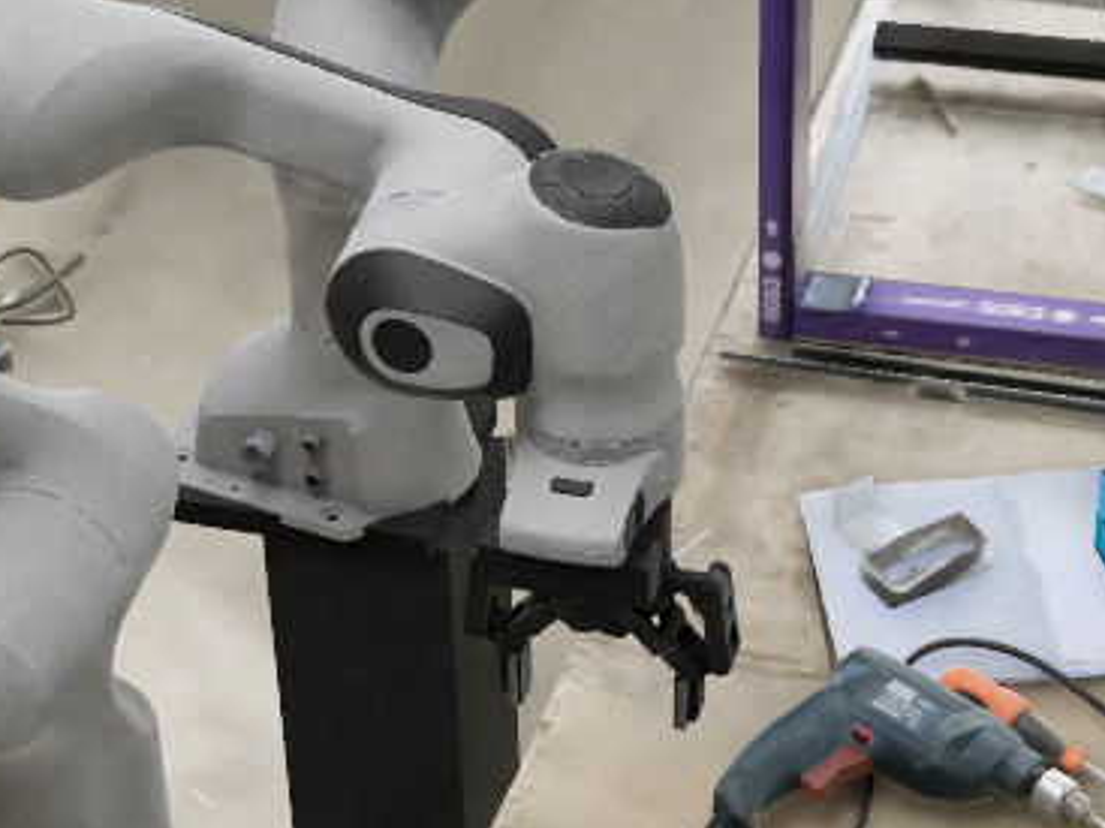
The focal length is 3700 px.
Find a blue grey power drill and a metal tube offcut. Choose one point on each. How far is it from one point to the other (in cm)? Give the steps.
Blue grey power drill: pixel (949, 766), depth ≈ 239.4 cm
Metal tube offcut: pixel (928, 534), depth ≈ 260.6 cm
Offset in the image plane ≈ 16.0 cm
Depth offset = 260.6 − 239.4 = 21.2 cm
Straight-line distance = √(offset in the image plane² + depth offset²) = √(16.0² + 21.2²) = 26.6 cm
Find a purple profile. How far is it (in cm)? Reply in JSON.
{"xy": [859, 308], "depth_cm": 279.5}
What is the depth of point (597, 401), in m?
1.854
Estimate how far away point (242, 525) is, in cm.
263.8
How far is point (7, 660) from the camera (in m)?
1.946
